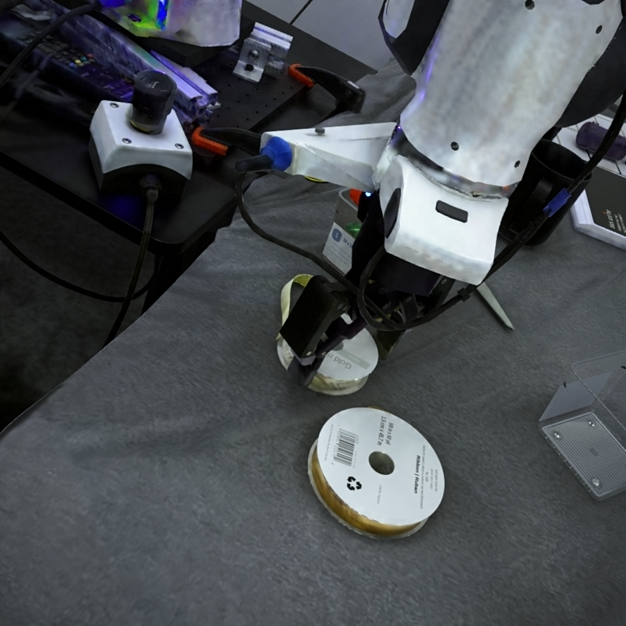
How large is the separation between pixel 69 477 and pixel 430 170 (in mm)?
296

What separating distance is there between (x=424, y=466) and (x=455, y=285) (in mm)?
280

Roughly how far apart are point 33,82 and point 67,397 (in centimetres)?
39.0

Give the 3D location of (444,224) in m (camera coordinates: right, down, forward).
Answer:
(0.078, -0.053, 0.457)

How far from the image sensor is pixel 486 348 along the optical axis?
0.74 meters

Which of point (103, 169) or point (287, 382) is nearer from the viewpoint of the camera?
point (287, 382)

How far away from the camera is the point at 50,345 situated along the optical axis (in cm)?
149.2

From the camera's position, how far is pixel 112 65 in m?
0.83

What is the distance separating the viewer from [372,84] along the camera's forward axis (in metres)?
1.08

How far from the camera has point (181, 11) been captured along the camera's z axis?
31.97 inches

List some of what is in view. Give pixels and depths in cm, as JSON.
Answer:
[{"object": "large white ribbon spool", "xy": [337, 452], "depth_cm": 55.0}, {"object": "emergency stop box", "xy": [131, 137], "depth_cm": 68.2}]

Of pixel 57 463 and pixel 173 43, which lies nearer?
pixel 57 463

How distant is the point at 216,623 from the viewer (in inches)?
17.75

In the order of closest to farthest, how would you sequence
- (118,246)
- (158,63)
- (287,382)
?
(287,382)
(158,63)
(118,246)

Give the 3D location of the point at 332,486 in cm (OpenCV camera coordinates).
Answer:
(1.4, 11.9, 52.8)

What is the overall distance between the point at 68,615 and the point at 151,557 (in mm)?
59

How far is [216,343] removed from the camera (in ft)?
2.02

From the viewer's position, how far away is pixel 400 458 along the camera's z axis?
0.57 meters
